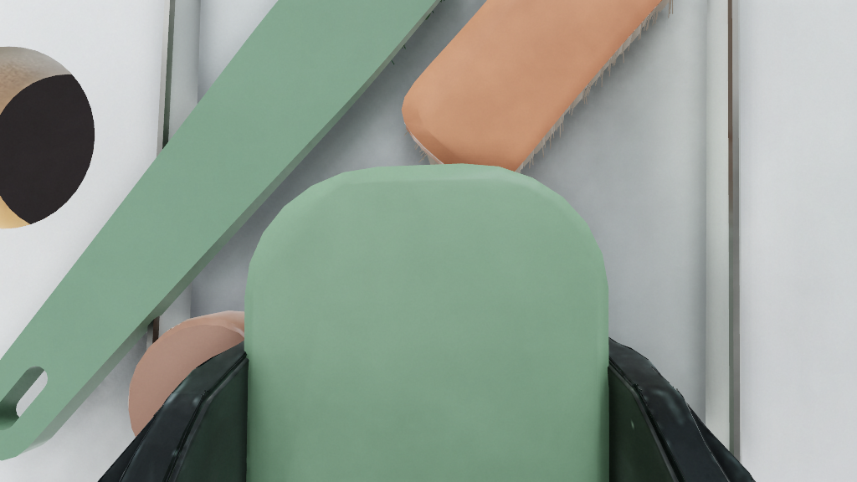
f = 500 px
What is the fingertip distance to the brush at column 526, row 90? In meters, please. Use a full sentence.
Measured at the fingertips, my distance to the brush at column 526, row 90 is 0.065m.
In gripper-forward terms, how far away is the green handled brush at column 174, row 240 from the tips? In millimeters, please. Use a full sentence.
Looking down the gripper's axis, the fingertips are behind the green handled brush at column 174, row 240 by 26mm.
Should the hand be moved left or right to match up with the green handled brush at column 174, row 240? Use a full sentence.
Horizontally, the green handled brush at column 174, row 240 is offset from the gripper to the left.
